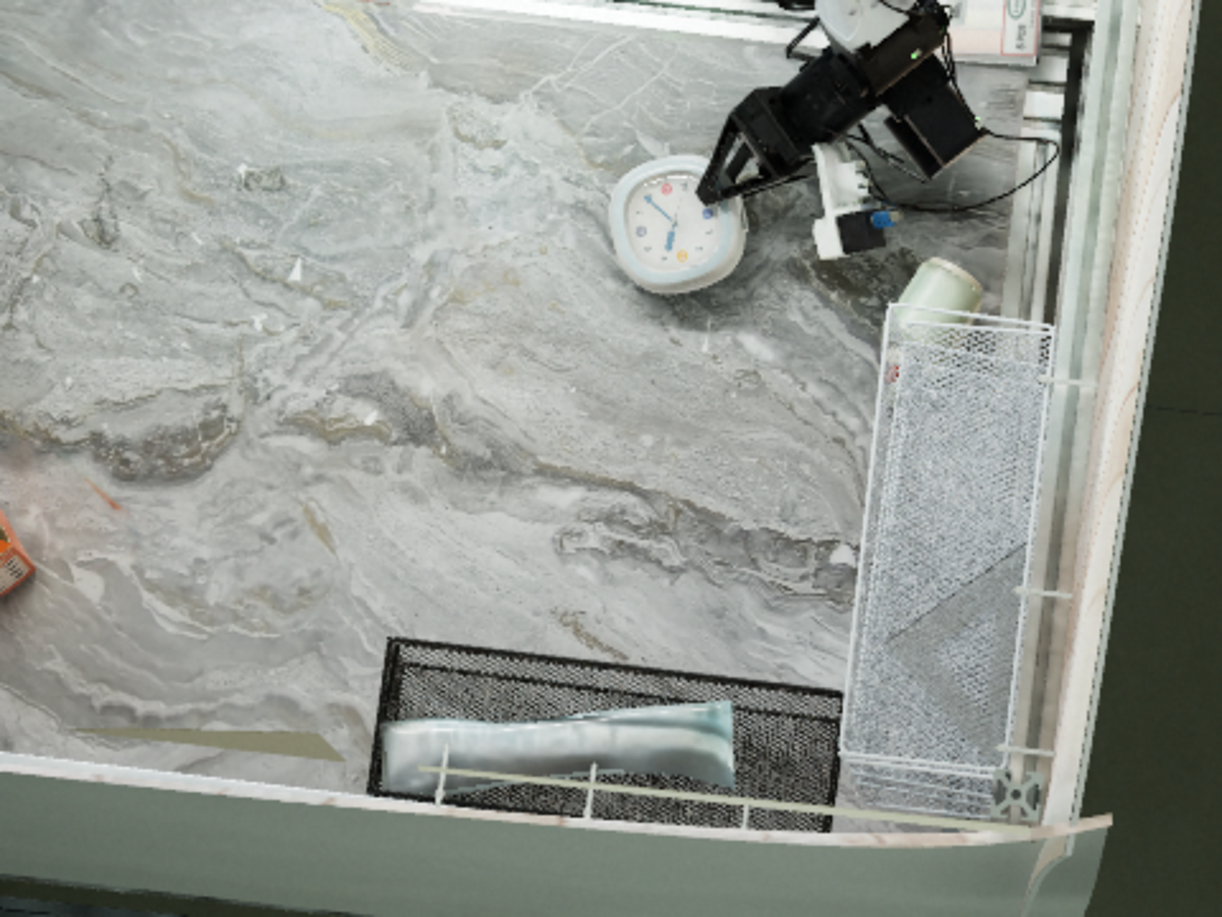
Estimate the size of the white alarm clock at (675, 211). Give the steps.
Physical span ≈ 10.6 cm
Endpoints: (662, 158), (695, 290)
Span in the image = √((695 - 662)² + (290 - 158)²) = 136 px
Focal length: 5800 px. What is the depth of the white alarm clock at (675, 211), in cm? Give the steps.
Distance from the camera = focal length × physical span / span in the image = 5800 × 10.6 / 136 = 452.1 cm
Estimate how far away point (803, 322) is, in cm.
453.5
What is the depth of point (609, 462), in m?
4.517
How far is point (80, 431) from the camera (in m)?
4.528
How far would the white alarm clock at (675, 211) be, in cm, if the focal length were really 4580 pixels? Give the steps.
Distance from the camera = focal length × physical span / span in the image = 4580 × 10.6 / 136 = 357.0 cm
